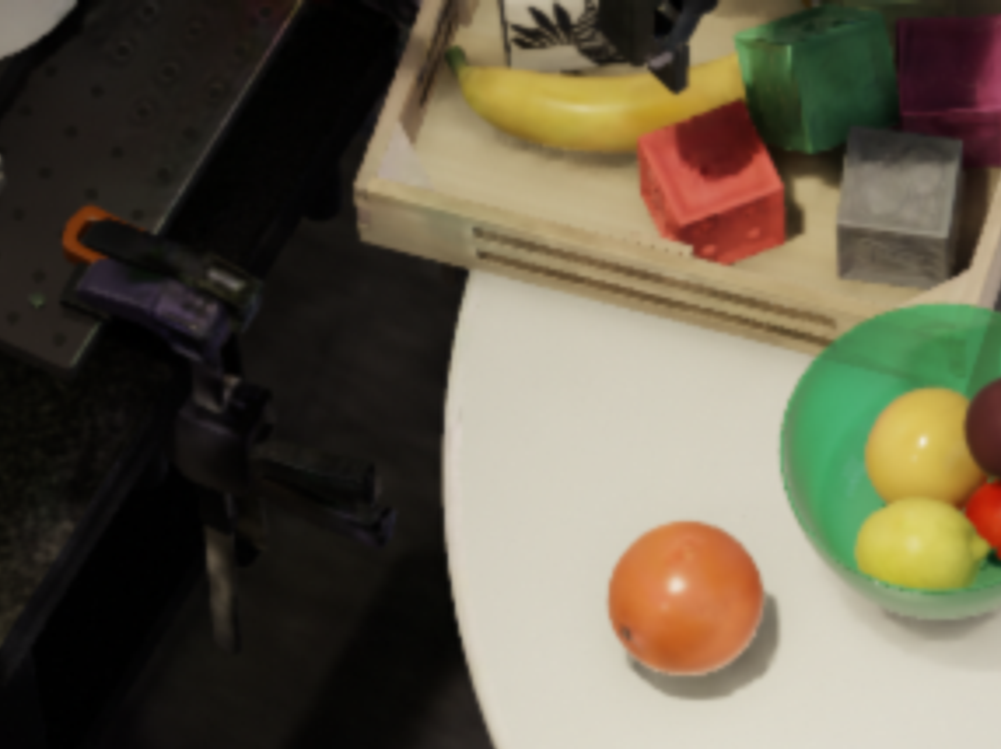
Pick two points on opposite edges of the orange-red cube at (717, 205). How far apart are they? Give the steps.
Real size: about 7.3 cm
Endpoints: (683, 119), (739, 258)
Apparent size = sqrt((739 - 683)^2 + (258 - 119)^2) = 150 px
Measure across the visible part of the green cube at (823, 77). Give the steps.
Real size: about 7.3 cm
Endpoints: (745, 95), (891, 62)
Apparent size = sqrt((891 - 745)^2 + (95 - 62)^2) = 150 px
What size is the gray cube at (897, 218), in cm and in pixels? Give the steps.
Real size: about 7.5 cm
Endpoints: (889, 286), (908, 133)
Apparent size = sqrt((908 - 889)^2 + (286 - 133)^2) = 154 px
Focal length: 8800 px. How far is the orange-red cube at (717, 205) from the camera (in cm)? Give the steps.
Depth = focal length * real size / apparent size = 8800 * 7.3 / 150 = 428.3 cm
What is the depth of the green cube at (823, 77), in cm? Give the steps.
Depth = focal length * real size / apparent size = 8800 * 7.3 / 150 = 428.3 cm
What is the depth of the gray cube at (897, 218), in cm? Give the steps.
Depth = focal length * real size / apparent size = 8800 * 7.5 / 154 = 428.6 cm
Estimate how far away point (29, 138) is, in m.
4.24
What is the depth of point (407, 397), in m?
5.36
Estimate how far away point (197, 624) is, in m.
5.29
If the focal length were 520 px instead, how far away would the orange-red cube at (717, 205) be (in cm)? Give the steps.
Depth = focal length * real size / apparent size = 520 * 7.3 / 150 = 25.3 cm
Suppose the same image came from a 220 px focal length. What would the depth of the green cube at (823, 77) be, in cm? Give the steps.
Depth = focal length * real size / apparent size = 220 * 7.3 / 150 = 10.7 cm
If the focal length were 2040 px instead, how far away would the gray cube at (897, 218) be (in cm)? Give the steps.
Depth = focal length * real size / apparent size = 2040 * 7.5 / 154 = 99.4 cm
